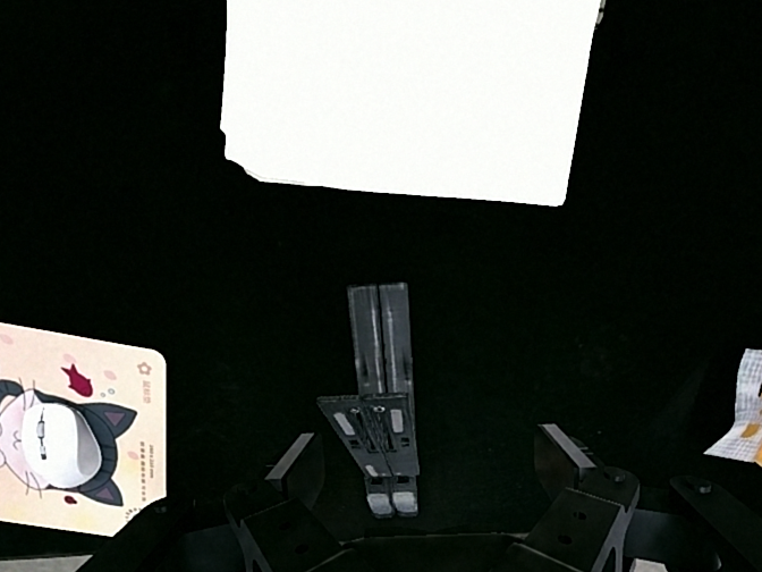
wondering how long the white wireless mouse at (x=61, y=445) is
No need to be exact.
4 inches
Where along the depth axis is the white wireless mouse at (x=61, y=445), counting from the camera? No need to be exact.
15 inches
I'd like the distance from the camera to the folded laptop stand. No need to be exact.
10 inches
